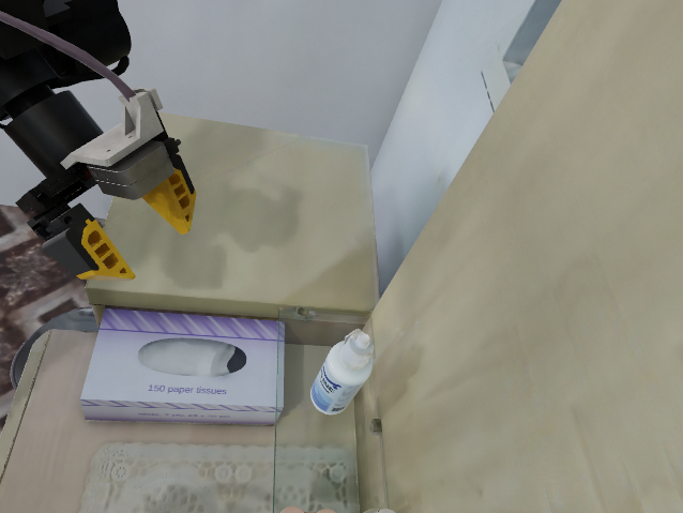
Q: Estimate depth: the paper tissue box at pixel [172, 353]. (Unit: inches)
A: 21.7
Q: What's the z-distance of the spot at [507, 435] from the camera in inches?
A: 11.9
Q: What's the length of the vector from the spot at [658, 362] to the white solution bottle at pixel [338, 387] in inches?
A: 11.7
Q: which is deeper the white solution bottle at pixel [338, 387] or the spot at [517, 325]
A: white solution bottle at pixel [338, 387]
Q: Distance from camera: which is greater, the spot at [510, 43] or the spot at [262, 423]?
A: spot at [510, 43]
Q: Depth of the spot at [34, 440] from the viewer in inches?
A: 20.6
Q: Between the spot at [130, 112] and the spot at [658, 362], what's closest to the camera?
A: spot at [658, 362]
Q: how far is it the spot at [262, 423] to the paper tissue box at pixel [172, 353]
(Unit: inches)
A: 5.4
